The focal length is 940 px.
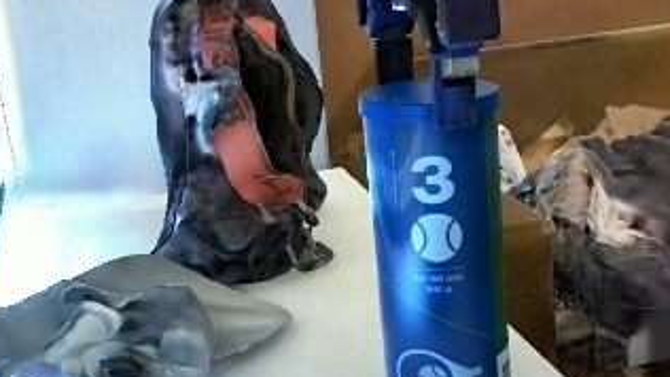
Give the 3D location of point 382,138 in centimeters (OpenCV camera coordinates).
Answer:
(2.6, -2.7, 51.0)

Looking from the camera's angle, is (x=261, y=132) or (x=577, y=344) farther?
(x=577, y=344)

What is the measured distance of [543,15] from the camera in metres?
1.888

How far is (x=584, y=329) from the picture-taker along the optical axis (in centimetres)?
130.4

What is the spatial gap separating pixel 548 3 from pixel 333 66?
0.452 meters

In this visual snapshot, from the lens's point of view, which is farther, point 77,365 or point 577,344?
point 577,344

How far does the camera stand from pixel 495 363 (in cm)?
54.4

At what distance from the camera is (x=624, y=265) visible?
1.329 m

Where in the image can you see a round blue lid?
(391, 109)

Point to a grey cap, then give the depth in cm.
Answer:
(109, 371), 58.3 cm

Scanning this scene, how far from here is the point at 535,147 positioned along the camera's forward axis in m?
1.803

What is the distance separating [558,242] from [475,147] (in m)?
0.976

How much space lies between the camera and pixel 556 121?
5.909 ft

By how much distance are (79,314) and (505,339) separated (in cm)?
30.0

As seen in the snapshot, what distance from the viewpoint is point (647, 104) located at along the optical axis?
1.839 metres

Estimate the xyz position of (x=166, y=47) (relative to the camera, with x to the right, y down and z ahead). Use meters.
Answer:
(-0.165, -0.138, 0.907)

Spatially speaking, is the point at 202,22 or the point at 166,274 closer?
the point at 166,274

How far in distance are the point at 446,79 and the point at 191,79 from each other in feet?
1.551

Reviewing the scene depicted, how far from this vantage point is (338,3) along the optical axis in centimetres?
178.1
